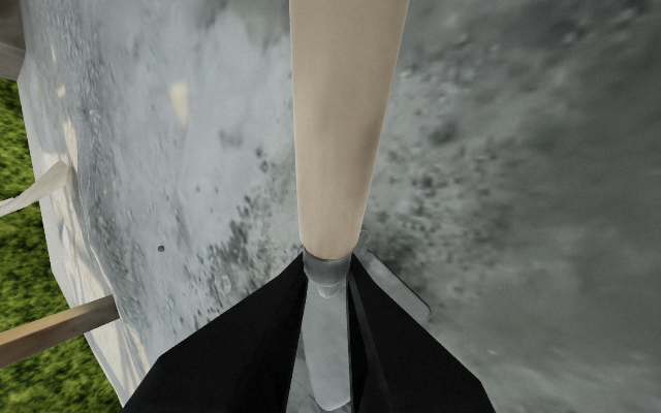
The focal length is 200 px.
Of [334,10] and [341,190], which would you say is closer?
[334,10]

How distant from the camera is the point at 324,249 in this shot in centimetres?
7.6

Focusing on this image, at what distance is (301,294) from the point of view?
0.323 feet

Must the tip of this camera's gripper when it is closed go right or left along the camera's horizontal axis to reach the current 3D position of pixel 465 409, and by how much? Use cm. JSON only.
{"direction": "right", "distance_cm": 2.4}

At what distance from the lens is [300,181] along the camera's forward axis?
69 mm

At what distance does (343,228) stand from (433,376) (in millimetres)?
44

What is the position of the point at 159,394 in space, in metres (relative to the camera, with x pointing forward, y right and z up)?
(0.035, -0.030, -0.033)

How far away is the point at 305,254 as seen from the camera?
3.40 inches

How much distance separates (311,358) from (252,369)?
20.2 cm

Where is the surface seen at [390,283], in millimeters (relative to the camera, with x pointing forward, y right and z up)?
(145, 43, -55)

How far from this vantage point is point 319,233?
0.073 m

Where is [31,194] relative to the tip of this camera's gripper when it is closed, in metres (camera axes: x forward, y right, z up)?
(0.605, -1.063, 0.072)

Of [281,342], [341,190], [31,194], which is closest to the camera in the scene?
[341,190]

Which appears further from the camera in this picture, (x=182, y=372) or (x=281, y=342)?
(x=281, y=342)

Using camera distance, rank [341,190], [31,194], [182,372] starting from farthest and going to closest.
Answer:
[31,194]
[341,190]
[182,372]

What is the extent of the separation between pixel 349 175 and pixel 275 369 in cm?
8.1

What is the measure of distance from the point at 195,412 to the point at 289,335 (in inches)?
2.31

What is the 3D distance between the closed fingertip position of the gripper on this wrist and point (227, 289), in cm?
22.9

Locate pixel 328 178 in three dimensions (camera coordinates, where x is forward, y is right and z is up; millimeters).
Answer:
(61, 0, 9)

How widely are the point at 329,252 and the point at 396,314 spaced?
0.030 metres

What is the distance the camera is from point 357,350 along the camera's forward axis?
84 millimetres

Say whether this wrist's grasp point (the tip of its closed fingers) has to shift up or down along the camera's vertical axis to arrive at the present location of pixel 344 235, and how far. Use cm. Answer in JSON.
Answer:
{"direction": "up", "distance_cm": 1.9}

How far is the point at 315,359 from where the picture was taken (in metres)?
0.202

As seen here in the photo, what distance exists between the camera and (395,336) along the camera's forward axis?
0.164 ft

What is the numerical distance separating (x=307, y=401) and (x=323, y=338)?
99mm

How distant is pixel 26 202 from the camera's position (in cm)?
73.8
